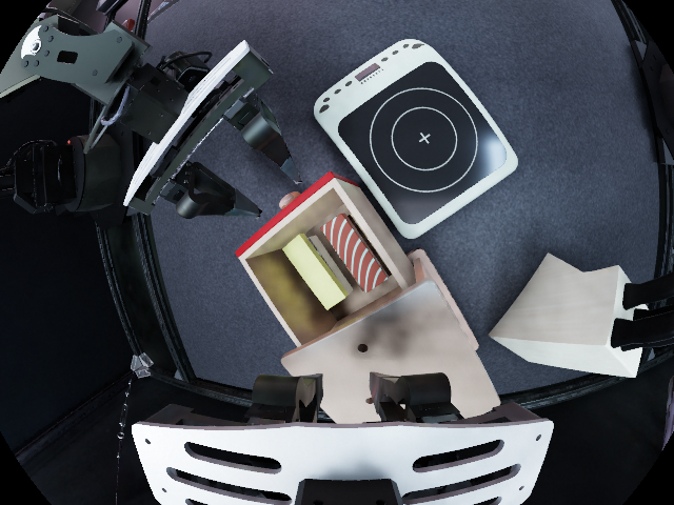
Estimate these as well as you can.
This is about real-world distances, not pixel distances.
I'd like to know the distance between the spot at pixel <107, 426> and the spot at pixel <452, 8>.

87 cm.

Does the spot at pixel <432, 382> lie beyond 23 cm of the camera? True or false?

False.

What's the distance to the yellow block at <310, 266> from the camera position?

26 cm.

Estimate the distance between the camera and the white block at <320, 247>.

28 cm.

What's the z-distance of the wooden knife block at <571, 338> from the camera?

15 cm.

